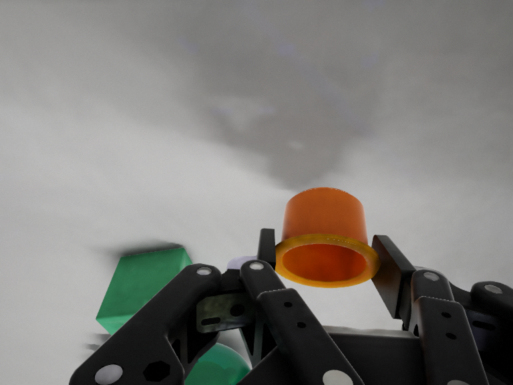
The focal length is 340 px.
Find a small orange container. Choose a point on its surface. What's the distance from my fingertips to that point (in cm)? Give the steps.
Where the fingertips would meet: pixel (320, 247), depth ~ 17.0 cm
Small orange container: pixel (337, 234), depth ~ 14.6 cm
Forward = object depth - fingertip depth = 14.6 - 17.0 = -2.4 cm
Right of the fingertips ~ 0.3 cm
Down from the fingertips ~ -0.9 cm
Total distance = sqrt(forward**2 + right**2 + down**2) = sqrt((-2.4)**2 + 0.3**2 + (-0.9)**2) = 2.6 cm
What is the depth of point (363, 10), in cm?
15.2
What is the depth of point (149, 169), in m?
0.212
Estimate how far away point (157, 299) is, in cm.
9.9
